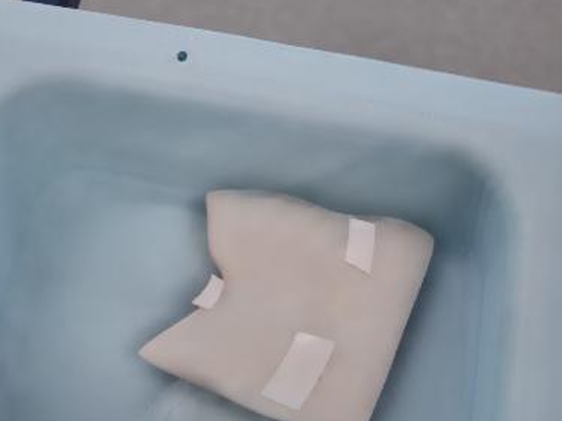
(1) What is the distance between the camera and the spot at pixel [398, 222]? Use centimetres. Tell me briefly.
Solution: Somewhere near 31.5 cm.
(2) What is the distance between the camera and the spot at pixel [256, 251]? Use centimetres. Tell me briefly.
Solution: Somewhere near 30.3 cm.
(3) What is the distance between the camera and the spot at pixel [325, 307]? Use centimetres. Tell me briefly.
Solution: Somewhere near 29.9 cm.
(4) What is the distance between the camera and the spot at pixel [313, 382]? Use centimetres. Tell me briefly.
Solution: Somewhere near 28.7 cm.
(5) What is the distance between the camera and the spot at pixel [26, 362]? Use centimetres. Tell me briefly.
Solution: Somewhere near 30.3 cm.
